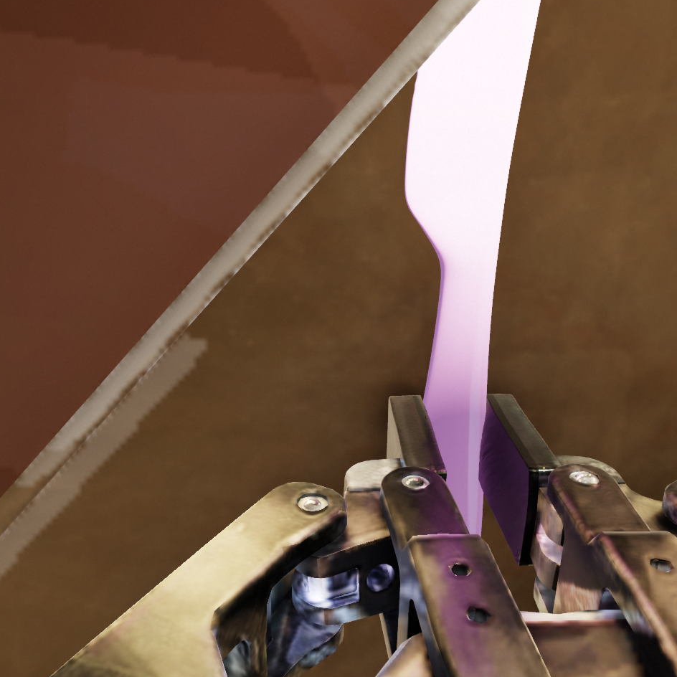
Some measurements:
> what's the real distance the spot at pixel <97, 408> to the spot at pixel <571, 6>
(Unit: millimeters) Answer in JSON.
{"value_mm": 129}
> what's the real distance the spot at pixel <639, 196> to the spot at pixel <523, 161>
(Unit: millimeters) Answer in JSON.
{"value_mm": 33}
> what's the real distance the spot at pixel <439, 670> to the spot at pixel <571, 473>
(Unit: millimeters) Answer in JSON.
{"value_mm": 57}
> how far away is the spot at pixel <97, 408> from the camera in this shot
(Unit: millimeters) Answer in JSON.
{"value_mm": 61}
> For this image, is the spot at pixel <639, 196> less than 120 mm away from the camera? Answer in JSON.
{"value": false}
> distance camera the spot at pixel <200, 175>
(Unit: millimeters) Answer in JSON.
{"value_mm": 29}
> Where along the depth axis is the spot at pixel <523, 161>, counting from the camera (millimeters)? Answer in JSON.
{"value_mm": 159}
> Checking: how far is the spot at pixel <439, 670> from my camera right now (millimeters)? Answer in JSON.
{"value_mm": 84}
